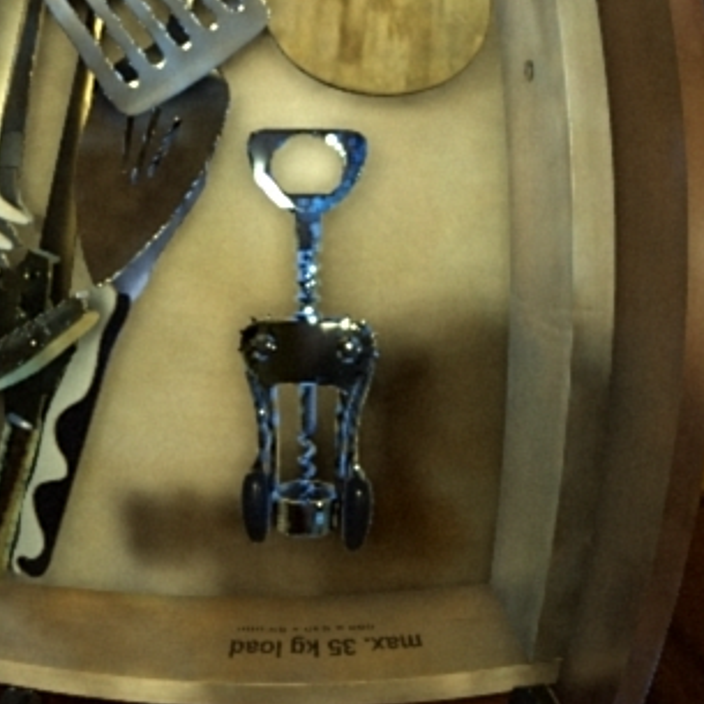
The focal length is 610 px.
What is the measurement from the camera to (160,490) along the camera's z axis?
27.7 cm

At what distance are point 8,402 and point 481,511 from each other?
0.23 metres

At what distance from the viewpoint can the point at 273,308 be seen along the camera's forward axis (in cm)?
26.3

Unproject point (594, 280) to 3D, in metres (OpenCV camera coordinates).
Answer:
(0.086, -0.024, 0.203)

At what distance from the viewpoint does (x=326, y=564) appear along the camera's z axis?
0.29m

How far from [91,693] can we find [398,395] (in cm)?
19.5

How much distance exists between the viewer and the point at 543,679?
9.42 inches

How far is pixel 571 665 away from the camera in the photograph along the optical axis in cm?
23.2

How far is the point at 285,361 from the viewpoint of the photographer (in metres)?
0.25

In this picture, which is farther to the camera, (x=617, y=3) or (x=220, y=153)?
(x=220, y=153)

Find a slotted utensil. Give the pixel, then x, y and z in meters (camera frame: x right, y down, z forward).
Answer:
(12, 35), at (-0.137, -0.130, 0.199)

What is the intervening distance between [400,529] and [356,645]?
61 millimetres

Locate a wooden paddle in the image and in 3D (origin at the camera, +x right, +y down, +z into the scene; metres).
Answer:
(428, 5), at (0.037, -0.148, 0.234)

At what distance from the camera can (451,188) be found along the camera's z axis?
10.18 inches

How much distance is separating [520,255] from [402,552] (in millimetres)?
153

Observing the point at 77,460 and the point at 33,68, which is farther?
the point at 77,460

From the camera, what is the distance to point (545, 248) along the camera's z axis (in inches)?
8.84

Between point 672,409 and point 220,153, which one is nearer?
point 672,409

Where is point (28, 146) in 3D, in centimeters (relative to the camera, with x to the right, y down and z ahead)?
(-14.6, -9.3, 23.8)
